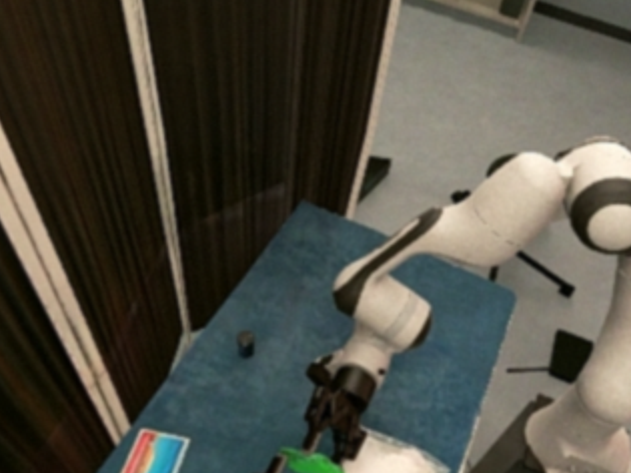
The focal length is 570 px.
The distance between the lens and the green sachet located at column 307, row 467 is 89.7 centimeters.
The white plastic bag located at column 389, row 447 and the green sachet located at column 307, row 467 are 24.1 centimeters apart.
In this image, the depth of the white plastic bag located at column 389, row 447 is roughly 107.7 centimeters.
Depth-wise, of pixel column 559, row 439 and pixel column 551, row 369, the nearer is pixel column 559, row 439.
